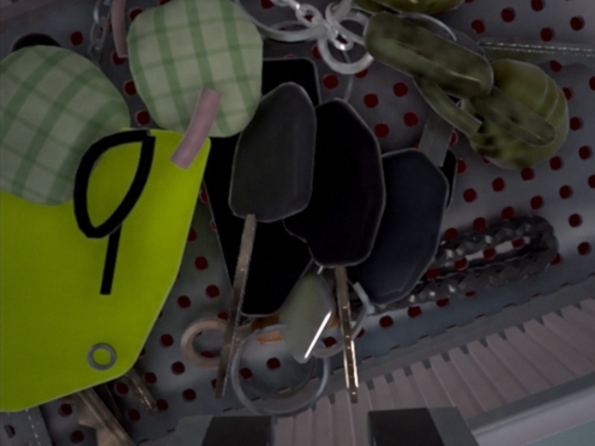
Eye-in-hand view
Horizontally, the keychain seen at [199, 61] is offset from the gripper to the left.
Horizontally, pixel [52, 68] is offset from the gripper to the left.
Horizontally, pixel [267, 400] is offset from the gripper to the left.
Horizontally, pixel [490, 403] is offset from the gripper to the right.
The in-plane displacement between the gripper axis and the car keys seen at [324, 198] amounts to one millimetre right and thirty-nine millimetres up.
